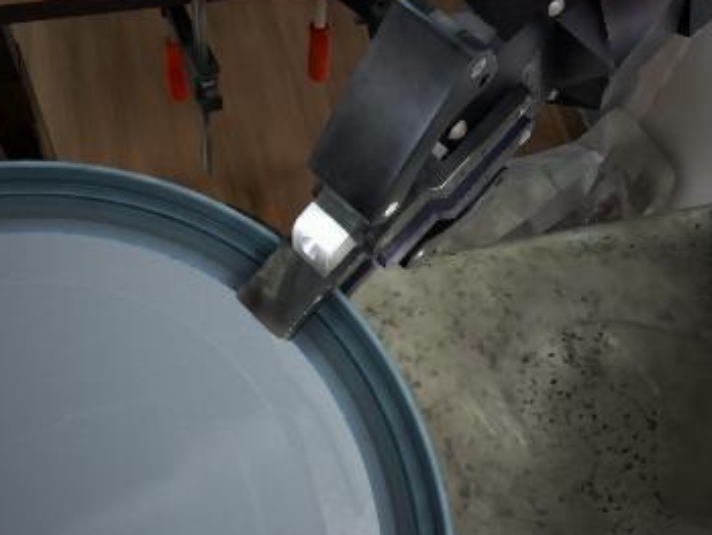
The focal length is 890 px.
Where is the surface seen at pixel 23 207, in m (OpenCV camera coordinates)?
(-0.108, -0.020, 0.292)

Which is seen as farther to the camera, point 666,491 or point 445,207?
point 666,491

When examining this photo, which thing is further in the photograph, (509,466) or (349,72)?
(349,72)

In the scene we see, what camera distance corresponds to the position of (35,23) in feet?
5.378

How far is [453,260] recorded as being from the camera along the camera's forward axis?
0.485 metres

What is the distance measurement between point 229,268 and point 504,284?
0.747 ft

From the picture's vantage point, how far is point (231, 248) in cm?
28.6

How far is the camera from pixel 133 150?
1.528m

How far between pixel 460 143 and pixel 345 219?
4.3cm

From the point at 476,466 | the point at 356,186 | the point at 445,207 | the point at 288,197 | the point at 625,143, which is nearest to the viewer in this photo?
the point at 356,186

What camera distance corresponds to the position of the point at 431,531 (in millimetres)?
253

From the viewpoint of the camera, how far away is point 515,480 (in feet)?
1.409

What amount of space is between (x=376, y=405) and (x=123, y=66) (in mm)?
1468

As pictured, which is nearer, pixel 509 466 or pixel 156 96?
pixel 509 466

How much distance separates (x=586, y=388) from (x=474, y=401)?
6.0cm

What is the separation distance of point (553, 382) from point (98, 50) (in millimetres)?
1376

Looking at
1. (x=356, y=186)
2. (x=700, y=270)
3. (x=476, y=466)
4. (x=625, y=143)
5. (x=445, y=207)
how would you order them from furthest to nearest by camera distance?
(x=625, y=143)
(x=700, y=270)
(x=476, y=466)
(x=445, y=207)
(x=356, y=186)

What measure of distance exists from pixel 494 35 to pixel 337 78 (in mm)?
1437

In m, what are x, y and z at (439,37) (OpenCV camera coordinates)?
(0.021, -0.057, 0.221)

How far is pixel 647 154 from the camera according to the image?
1132 mm

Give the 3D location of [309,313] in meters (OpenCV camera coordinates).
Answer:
(-0.014, 0.014, 0.271)

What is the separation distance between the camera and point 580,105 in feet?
1.009

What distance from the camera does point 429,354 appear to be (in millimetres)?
457
